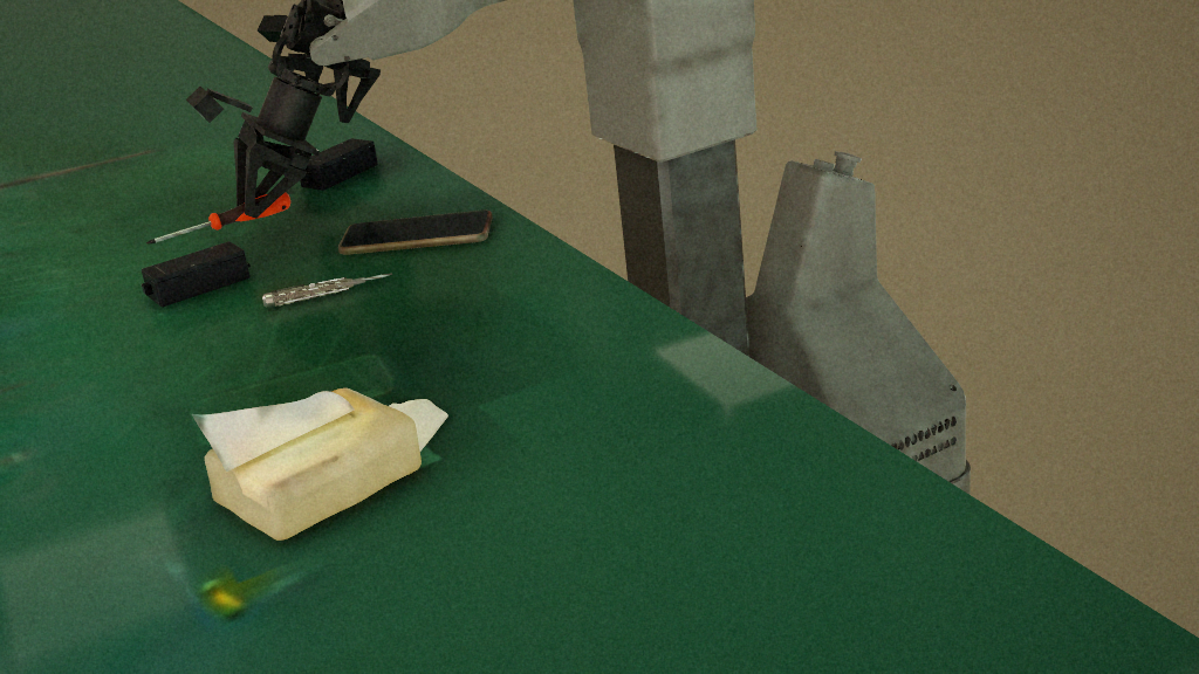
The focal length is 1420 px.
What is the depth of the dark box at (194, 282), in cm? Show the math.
Real size ≈ 11.4 cm
Opposite edges: (142, 292), (249, 272)
Size in pixels = √((249 − 142)² + (292 − 272)²) = 109 px
Distance = focal length × real size ÷ size in pixels = 1420 × 11.4 ÷ 109 = 148.5 cm
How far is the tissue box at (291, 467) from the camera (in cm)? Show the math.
Real size ≈ 16.6 cm
Opposite edges: (209, 482), (419, 444)
Size in pixels = √((419 − 209)² + (482 − 444)²) = 213 px
Distance = focal length × real size ÷ size in pixels = 1420 × 16.6 ÷ 213 = 110.7 cm
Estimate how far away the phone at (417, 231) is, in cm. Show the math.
Real size ≈ 17.1 cm
Opposite edges: (340, 240), (490, 224)
Size in pixels = √((490 − 340)² + (240 − 224)²) = 151 px
Distance = focal length × real size ÷ size in pixels = 1420 × 17.1 ÷ 151 = 160.8 cm
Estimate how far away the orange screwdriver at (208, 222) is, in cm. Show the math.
Real size ≈ 11.0 cm
Opposite edges: (147, 241), (244, 212)
Size in pixels = √((244 − 147)² + (241 − 212)²) = 101 px
Distance = focal length × real size ÷ size in pixels = 1420 × 11.0 ÷ 101 = 154.7 cm
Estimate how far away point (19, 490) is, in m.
1.190
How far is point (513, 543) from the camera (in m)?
1.041
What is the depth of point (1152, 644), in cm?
86.7
